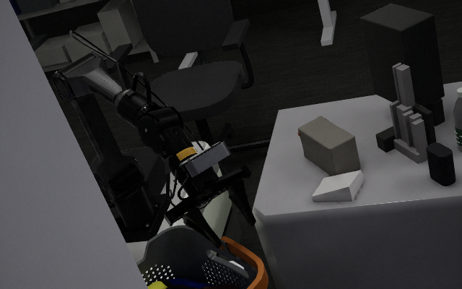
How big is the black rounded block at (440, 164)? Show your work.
Actual span ≈ 11.9 cm
Edge pixels: (437, 142), (444, 186)
Span in the image = √((444 - 437)² + (186 - 142)²) = 45 px
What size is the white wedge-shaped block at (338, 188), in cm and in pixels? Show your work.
Actual span ≈ 14.2 cm
Edge pixels: (312, 194), (361, 184)
Span in the image = √((361 - 312)² + (194 - 184)²) = 50 px
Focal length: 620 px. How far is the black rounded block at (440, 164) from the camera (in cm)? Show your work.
Distance = focal length · actual span / span in the image = 620 · 11.9 / 45 = 164.0 cm
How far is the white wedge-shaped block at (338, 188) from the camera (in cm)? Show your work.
Distance = focal length · actual span / span in the image = 620 · 14.2 / 50 = 176.1 cm
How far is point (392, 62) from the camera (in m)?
1.841
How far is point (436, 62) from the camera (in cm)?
182.5
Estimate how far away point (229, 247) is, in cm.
107.7
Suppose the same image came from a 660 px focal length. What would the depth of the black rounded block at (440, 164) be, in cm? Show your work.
Distance = focal length · actual span / span in the image = 660 · 11.9 / 45 = 174.5 cm
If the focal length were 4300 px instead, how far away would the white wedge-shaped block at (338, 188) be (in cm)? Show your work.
Distance = focal length · actual span / span in the image = 4300 · 14.2 / 50 = 1221.2 cm
